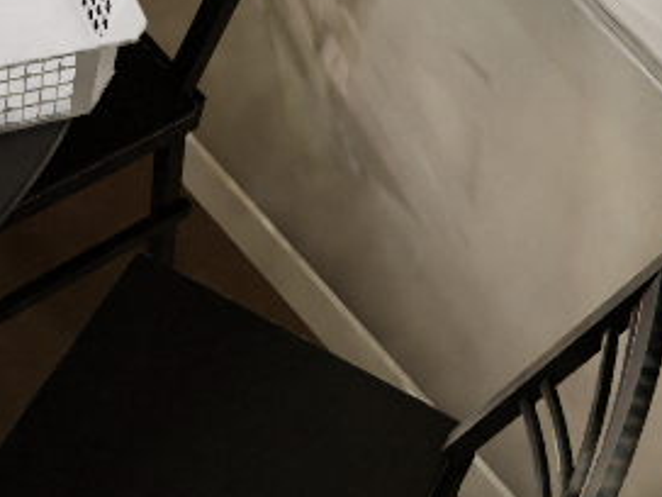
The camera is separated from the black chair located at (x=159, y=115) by 1.77 m.
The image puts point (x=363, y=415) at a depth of 1.63 m.
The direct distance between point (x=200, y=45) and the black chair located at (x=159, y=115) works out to 0.10 m.
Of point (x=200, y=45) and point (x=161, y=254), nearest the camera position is point (x=200, y=45).
